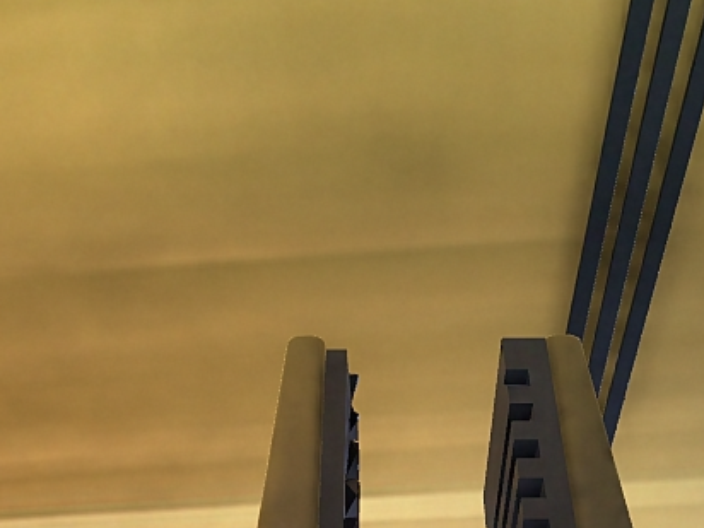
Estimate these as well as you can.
deeper of the surface at (x=291, y=422) and the surface at (x=691, y=369): surface at (x=691, y=369)
shallower of the surface at (x=69, y=404) and the surface at (x=621, y=156): surface at (x=621, y=156)
depth of the surface at (x=24, y=246) (m): 0.162
depth to the surface at (x=2, y=354) (m): 0.177
estimated 3D distance, the surface at (x=621, y=156) to the surface at (x=24, y=246) (m): 0.086
camera depth of the surface at (x=624, y=250) (m): 0.160
